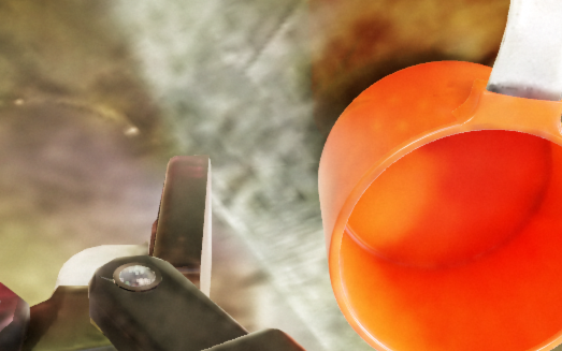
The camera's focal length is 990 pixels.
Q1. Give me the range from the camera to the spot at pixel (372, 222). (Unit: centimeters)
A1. Approximately 21.0 centimeters.

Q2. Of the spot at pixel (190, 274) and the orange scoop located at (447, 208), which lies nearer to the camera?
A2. Pretty sure it's the spot at pixel (190, 274).

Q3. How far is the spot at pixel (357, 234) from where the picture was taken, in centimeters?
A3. Somewhere near 21.1 centimeters.

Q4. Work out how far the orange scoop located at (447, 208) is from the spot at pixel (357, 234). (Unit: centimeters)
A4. About 2.0 centimeters.

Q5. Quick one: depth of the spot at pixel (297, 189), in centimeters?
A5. 22.2 centimeters, roughly.

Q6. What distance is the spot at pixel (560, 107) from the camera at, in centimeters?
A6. 16.5 centimeters or so.

